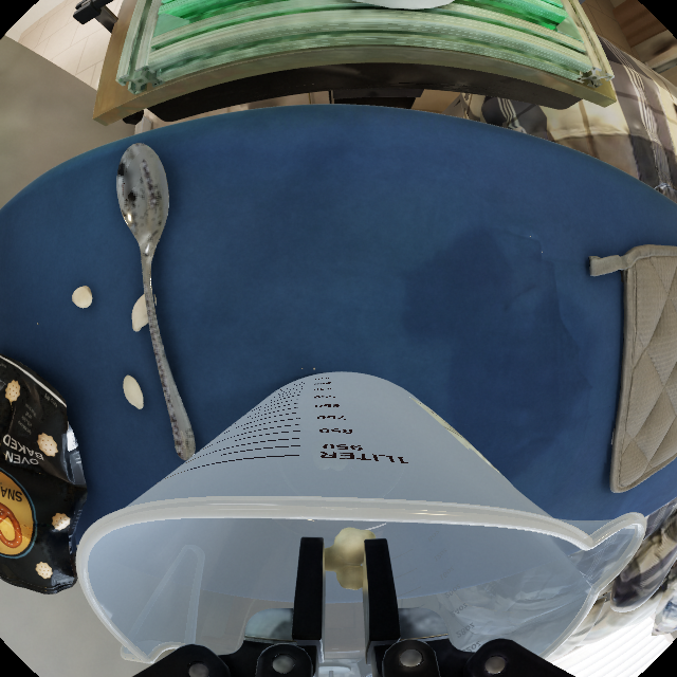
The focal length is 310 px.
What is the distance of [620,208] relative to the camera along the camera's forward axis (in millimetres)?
140

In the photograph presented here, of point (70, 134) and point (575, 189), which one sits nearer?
point (575, 189)

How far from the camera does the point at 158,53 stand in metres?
0.155

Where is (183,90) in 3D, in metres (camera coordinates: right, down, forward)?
(-0.154, -0.246, 0.213)

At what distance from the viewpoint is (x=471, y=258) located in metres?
0.144

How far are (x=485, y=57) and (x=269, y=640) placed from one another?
0.404m

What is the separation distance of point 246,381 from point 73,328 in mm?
123

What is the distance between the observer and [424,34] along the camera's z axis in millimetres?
176

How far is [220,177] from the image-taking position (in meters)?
0.136

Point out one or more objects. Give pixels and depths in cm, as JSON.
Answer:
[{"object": "silver spoon", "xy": [136, 209], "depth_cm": 13.4}]

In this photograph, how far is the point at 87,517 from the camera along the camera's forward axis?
0.172 metres

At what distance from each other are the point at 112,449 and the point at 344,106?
250mm

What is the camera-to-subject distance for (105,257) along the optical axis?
0.140 metres

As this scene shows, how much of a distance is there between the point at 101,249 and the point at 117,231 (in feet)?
0.053

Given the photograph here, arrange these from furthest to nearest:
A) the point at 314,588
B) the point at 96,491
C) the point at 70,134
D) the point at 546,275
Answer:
the point at 70,134
the point at 96,491
the point at 546,275
the point at 314,588

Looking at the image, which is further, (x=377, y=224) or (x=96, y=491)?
(x=96, y=491)

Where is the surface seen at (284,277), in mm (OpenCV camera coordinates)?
(-26, -29, 144)

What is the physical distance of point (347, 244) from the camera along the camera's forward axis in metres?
0.143
